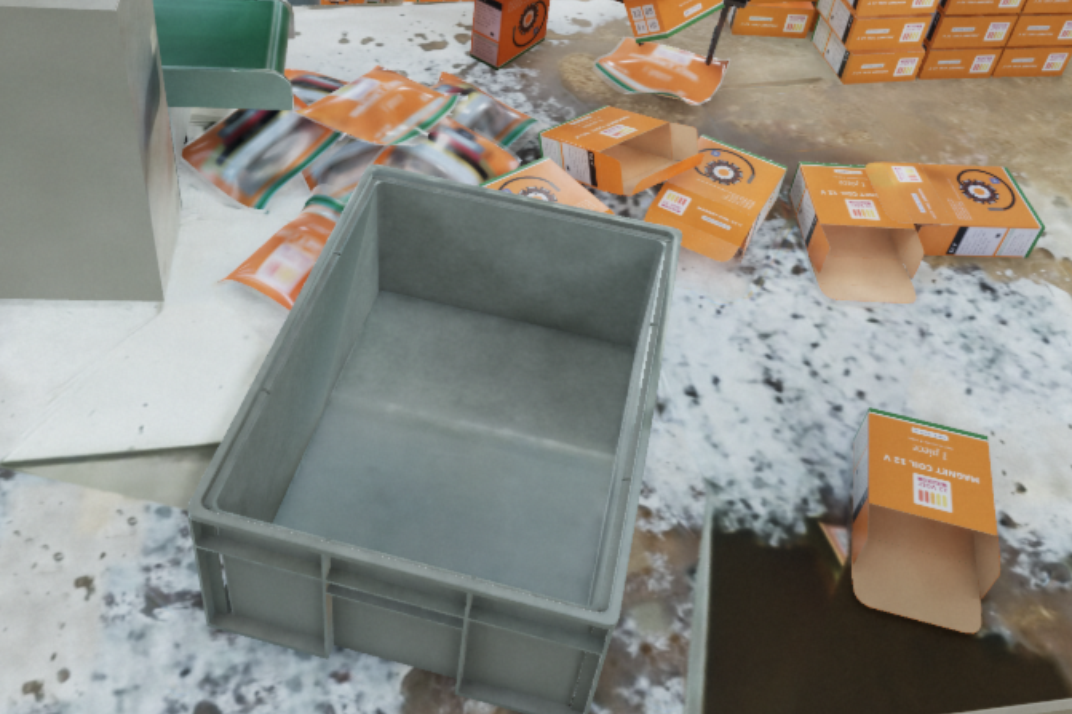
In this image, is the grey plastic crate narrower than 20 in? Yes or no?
Yes.
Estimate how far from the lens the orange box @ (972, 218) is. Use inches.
47.2
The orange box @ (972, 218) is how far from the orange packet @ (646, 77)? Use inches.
16.4
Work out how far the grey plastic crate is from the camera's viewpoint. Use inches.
37.4
